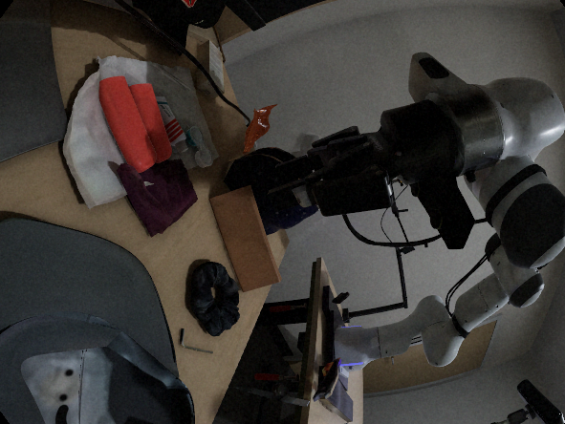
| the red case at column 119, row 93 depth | 19.1 centimeters |
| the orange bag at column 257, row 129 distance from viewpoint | 48.7 centimeters |
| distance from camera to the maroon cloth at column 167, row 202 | 26.3 centimeters |
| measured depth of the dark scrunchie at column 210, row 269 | 28.3 centimeters |
